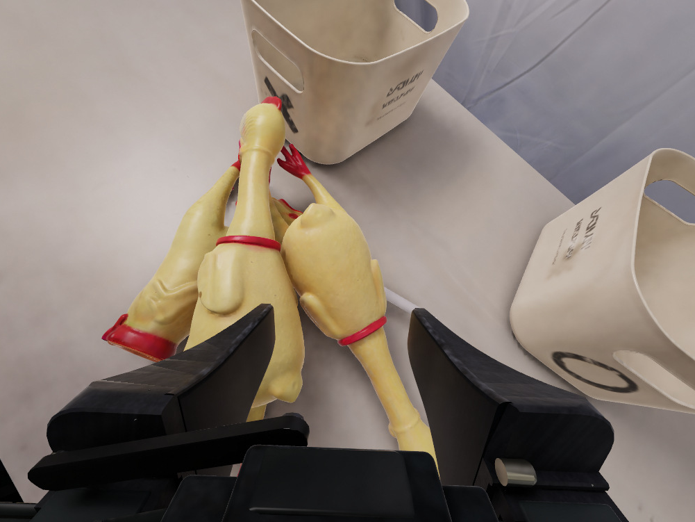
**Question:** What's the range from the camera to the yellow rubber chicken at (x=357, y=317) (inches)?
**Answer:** ~8.8 inches.

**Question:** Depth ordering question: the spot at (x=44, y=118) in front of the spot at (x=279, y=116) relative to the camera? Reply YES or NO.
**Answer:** NO.

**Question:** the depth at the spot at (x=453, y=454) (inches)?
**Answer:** ~3.0 inches.

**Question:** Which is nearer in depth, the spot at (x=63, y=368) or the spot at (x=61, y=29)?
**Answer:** The spot at (x=63, y=368).

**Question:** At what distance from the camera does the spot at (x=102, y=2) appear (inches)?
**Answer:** ~15.8 inches.

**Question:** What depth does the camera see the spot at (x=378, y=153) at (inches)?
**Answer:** ~15.8 inches.

